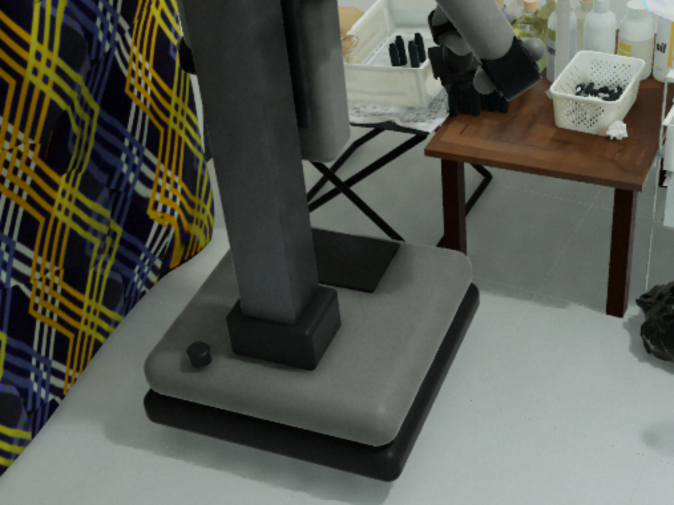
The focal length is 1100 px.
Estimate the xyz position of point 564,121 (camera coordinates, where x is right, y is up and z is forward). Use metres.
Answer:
(0.430, 0.248, 2.087)

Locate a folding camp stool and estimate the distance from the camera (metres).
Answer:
(410, 118), 2.144 metres

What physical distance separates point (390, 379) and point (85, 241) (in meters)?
0.674

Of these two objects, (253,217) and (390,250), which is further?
(390,250)

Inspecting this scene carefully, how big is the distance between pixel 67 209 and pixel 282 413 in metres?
0.565

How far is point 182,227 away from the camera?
2335 millimetres

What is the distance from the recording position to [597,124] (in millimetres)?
2053

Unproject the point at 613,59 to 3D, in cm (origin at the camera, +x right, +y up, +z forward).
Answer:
(53.8, 37.6, 214.6)

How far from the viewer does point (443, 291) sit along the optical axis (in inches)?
77.89

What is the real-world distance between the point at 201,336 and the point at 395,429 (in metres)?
0.393

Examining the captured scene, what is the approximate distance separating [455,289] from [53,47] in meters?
0.816

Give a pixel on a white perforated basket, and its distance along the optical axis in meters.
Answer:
(559, 89), 2.099 meters

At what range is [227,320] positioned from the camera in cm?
184.2

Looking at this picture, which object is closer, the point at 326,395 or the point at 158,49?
the point at 326,395

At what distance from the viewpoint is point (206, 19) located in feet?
4.921

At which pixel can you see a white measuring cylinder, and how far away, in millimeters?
(562,1), 2068 millimeters

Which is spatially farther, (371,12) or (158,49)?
(371,12)

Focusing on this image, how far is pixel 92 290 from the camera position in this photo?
2155mm

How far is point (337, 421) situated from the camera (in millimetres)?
1782

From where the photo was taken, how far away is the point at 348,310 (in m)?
1.954
